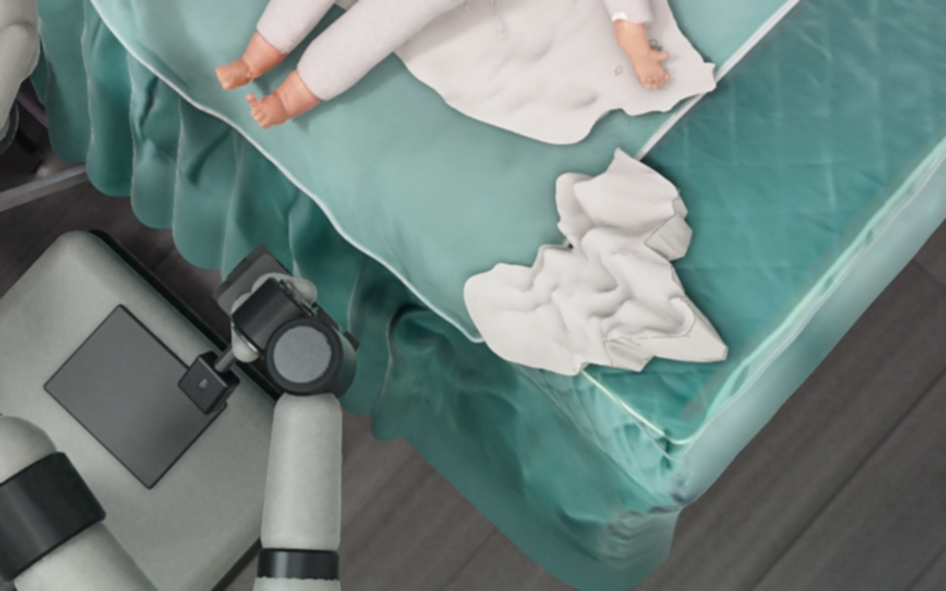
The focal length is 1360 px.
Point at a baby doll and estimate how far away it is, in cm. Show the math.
Location: (325, 74)
Opposite edges: (336, 20), (369, 70)
Span in the image = sqrt((369 - 336)^2 + (70 - 20)^2) = 60 px
Actual span: about 5.6 cm
Distance = focal length * actual span / span in the image = 1360 * 5.6 / 60 = 126.9 cm
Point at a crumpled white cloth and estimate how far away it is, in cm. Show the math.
Location: (578, 307)
Opposite edges: (469, 313), (687, 249)
Span in the image = sqrt((687 - 469)^2 + (313 - 249)^2) = 227 px
Actual span: about 21.4 cm
Distance = focal length * actual span / span in the image = 1360 * 21.4 / 227 = 128.2 cm
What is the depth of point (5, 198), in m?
1.718
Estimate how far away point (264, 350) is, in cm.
110.3
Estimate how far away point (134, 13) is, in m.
1.414
